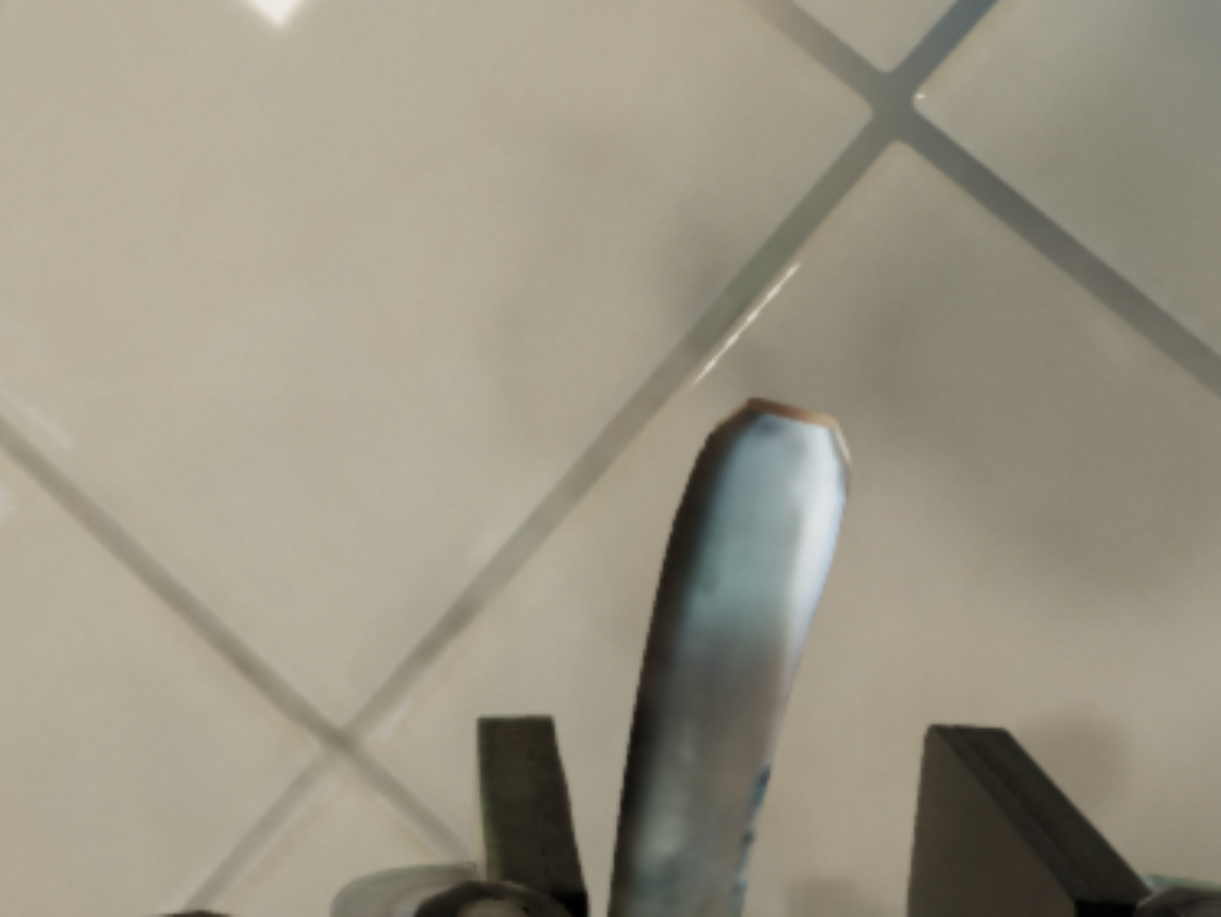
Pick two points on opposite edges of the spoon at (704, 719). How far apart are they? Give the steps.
Actual size ≈ 1.2 cm
Opposite edges: (636, 703), (776, 737)
Size in pixels = √((776 − 636)² + (737 − 703)²) = 144 px
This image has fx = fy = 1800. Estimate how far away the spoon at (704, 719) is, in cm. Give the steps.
Distance = focal length × actual size / size in pixels = 1800 × 1.2 / 144 = 15.0 cm
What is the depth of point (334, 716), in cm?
25.3
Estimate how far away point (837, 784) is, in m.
0.24
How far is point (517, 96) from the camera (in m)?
0.24
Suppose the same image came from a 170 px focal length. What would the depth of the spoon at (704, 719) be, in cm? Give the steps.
Distance = focal length × actual size / size in pixels = 170 × 1.2 / 144 = 1.4 cm
